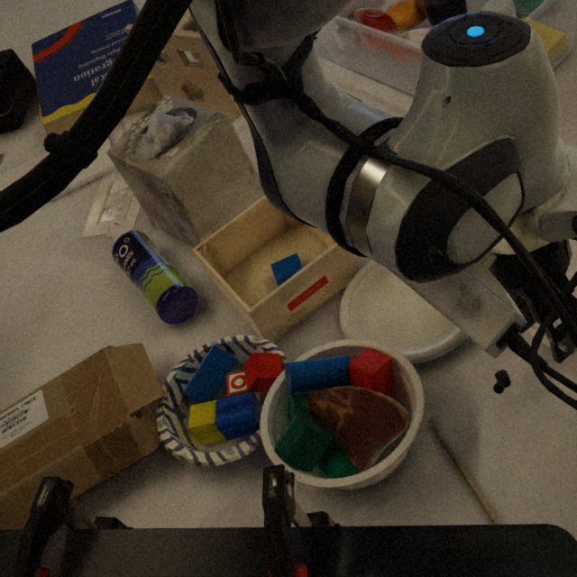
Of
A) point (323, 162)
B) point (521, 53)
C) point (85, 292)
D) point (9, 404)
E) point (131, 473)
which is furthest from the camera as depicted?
point (85, 292)

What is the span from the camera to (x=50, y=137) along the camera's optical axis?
0.255 meters

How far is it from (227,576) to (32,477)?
31.2cm

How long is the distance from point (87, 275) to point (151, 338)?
0.162 meters

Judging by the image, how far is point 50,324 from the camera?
111.0 centimetres

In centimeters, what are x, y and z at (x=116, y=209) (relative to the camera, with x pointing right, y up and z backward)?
(-22.9, 10.5, -120.4)

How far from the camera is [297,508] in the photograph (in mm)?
678

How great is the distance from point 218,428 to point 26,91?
2.606ft

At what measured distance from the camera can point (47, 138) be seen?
0.837 ft

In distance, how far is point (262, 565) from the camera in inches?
25.85

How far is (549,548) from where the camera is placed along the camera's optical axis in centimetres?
59.9

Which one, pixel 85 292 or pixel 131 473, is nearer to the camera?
pixel 131 473

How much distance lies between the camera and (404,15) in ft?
4.010

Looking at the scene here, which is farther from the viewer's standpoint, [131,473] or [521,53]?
[131,473]

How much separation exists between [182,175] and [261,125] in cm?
42.6

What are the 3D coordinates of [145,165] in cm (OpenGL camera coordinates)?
(-16.2, 14.0, -102.5)

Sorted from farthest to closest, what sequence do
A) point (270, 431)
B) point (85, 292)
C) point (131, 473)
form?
point (85, 292)
point (131, 473)
point (270, 431)

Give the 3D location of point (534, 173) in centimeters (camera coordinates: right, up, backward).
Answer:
(16.9, 7.9, -62.2)

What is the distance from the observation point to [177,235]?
3.662 feet

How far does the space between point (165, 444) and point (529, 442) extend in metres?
0.348

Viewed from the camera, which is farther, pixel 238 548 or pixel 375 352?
pixel 375 352

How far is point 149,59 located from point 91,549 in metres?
0.545

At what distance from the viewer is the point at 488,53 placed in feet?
1.830
